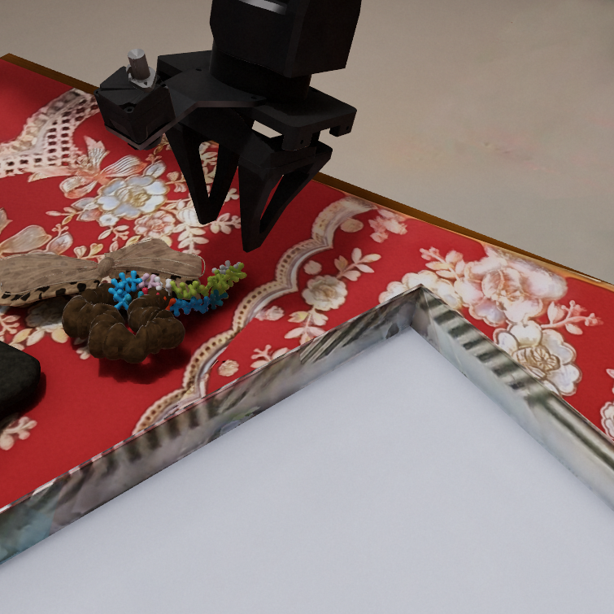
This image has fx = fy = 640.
[request] What distance separates the multicolour knobbly bracelet at (x=234, y=276) from the camera (millimeters)? Reply in plain English.
[reply] Maybe 437 mm.
[request] What distance separates the spot at (x=514, y=298) from the camera (millimeters)? Reply in plain English.
[reply] Maybe 453 mm.
[request] What distance separates the spot at (x=153, y=193) from the camera (millimeters)? Reply in plain English.
[reply] Maybe 512 mm.
[request] What distance separates the spot at (x=385, y=254) from the camera (millimeters)? Reply in plain English.
[reply] Maybe 477 mm.
